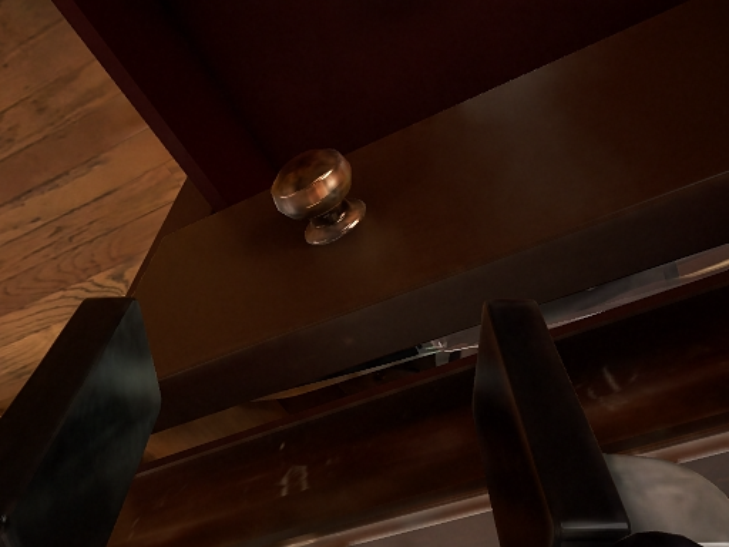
Need depth of the spot at <0, 306> from the camera. In cm, please.

Approx. 100.6 centimeters

which one is more distant the spot at <426, 248> or the spot at <135, 44>

The spot at <135, 44>

I need to know: is the spot at <275, 513> over 7 centimeters from the camera? Return a boolean.

True

Which is the closer of the two, the spot at <450, 376> or the spot at <195, 532>?

The spot at <195, 532>

